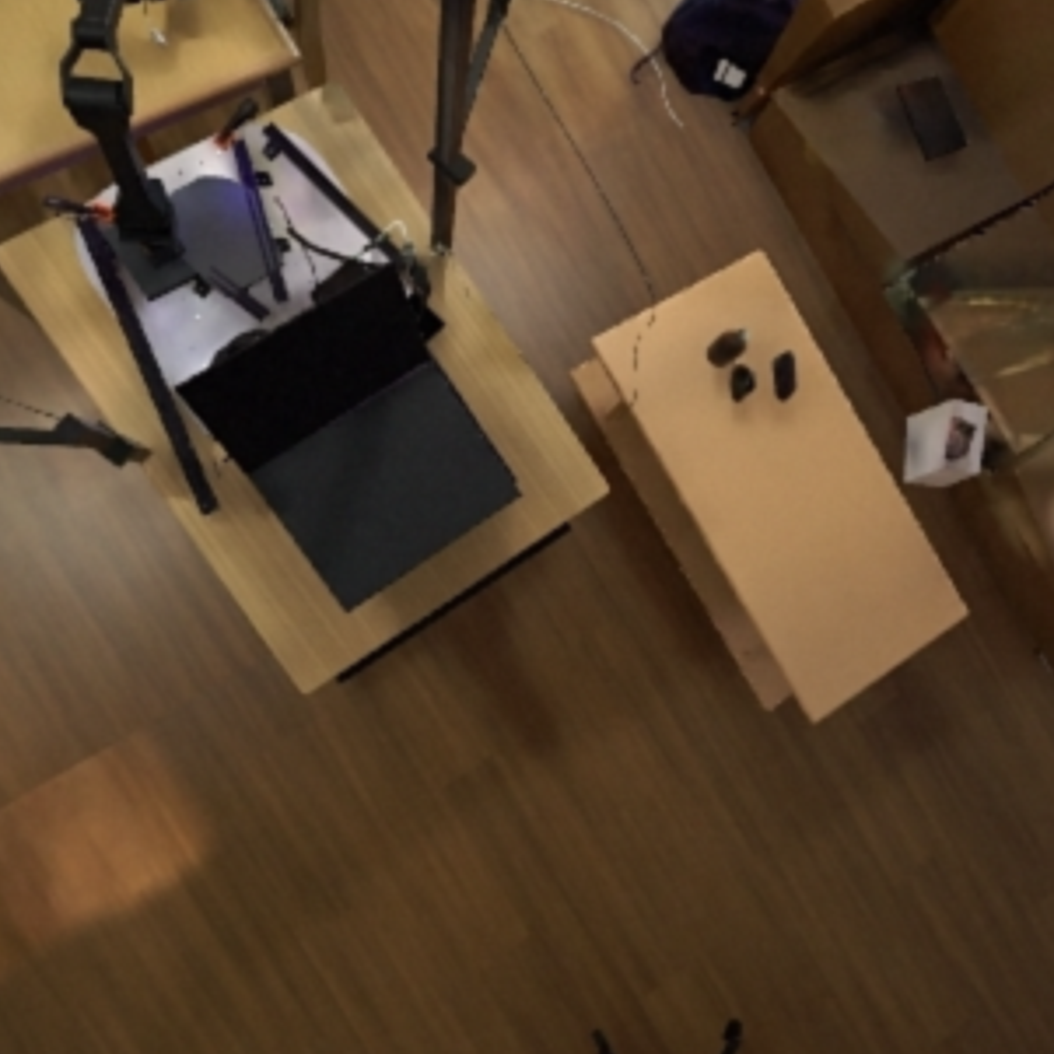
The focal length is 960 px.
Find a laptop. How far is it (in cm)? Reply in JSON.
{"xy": [334, 456], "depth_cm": 165.5}
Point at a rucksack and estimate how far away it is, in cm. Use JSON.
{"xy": [695, 33], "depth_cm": 267.5}
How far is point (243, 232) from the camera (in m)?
1.745
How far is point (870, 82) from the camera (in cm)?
260.1
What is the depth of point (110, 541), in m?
2.333
